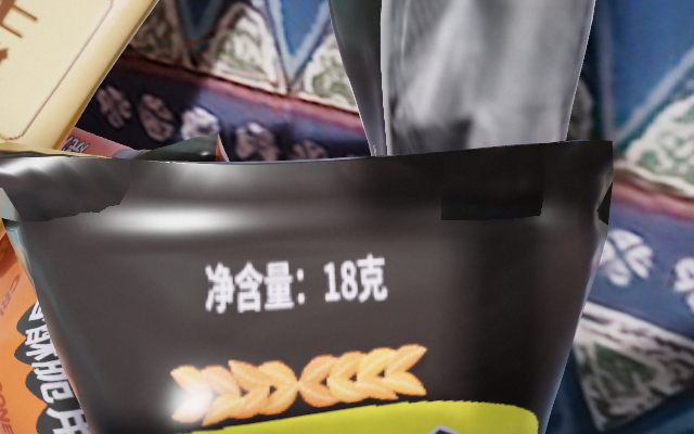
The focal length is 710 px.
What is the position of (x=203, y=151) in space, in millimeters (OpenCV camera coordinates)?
(-23, -11, 117)

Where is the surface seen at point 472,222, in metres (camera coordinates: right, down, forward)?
(0.020, 0.001, 0.112)

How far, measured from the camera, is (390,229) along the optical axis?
0.111 meters

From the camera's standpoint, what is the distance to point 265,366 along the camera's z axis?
0.102m

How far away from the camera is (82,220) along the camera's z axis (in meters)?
0.107

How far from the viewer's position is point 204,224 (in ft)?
0.352

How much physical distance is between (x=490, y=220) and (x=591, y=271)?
0.058 feet

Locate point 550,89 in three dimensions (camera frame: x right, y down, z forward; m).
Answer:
(0.033, -0.021, 0.117)

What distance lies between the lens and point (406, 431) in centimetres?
10.8

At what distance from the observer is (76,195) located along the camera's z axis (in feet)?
0.346

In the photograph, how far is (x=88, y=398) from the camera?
105mm

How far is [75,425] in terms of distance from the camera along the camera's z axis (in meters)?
0.139

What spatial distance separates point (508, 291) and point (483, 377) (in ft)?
0.044

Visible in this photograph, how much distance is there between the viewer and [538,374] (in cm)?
11.1

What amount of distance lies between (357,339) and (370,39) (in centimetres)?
5.0

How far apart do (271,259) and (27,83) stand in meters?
0.054

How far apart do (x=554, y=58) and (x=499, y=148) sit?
0.78 inches

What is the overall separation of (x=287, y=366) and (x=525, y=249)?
0.040 meters
